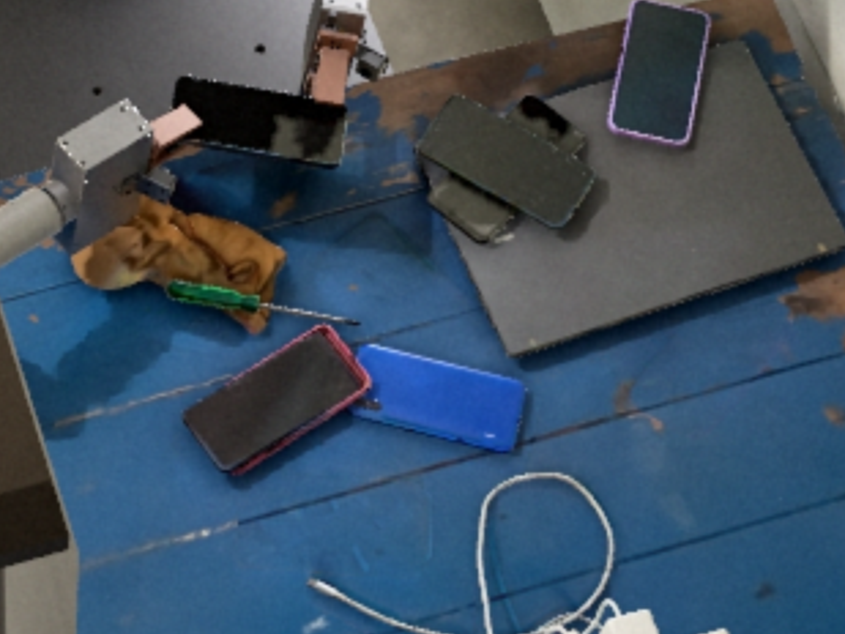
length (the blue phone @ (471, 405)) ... 0.5 ft
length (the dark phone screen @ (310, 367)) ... 0.5 ft
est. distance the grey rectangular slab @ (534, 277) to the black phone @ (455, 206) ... 0.3 ft
